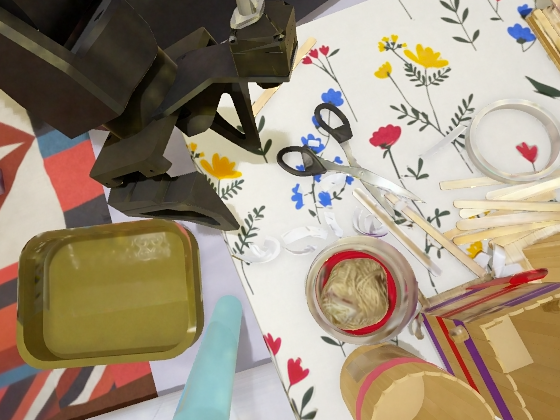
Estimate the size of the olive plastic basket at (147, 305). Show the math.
True size ≈ 25.3 cm
Opposite edges: (17, 301), (201, 286)
Size in pixels = √((201 - 17)² + (301 - 286)²) = 185 px
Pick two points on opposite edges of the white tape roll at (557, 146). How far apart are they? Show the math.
True size ≈ 7.6 cm
Opposite edges: (485, 174), (508, 99)
Size in pixels = √((508 - 485)² + (174 - 99)²) = 78 px
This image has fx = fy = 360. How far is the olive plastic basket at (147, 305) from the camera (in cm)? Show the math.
Distance = focal length × true size / size in pixels = 360 × 25.3 / 185 = 49.2 cm
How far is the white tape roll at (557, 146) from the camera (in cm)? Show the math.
Distance = focal length × true size / size in pixels = 360 × 7.6 / 78 = 35.1 cm
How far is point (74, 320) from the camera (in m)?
0.539
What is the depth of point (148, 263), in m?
0.544
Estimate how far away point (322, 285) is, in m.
0.310
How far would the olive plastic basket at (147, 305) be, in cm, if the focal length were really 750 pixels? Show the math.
Distance = focal length × true size / size in pixels = 750 × 25.3 / 185 = 102.6 cm
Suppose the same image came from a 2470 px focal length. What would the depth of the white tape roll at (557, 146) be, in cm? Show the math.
Distance = focal length × true size / size in pixels = 2470 × 7.6 / 78 = 240.7 cm
